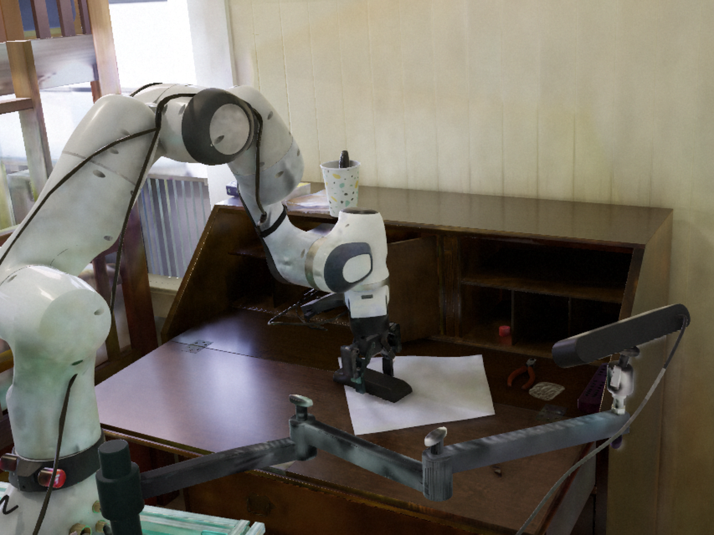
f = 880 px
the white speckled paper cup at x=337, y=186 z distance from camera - 1.9 m
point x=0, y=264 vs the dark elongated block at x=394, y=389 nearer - Point x=0, y=264
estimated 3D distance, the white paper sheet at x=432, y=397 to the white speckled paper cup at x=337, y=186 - 0.5 m
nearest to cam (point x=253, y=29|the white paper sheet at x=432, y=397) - The white paper sheet at x=432, y=397
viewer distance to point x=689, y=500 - 2.0 m
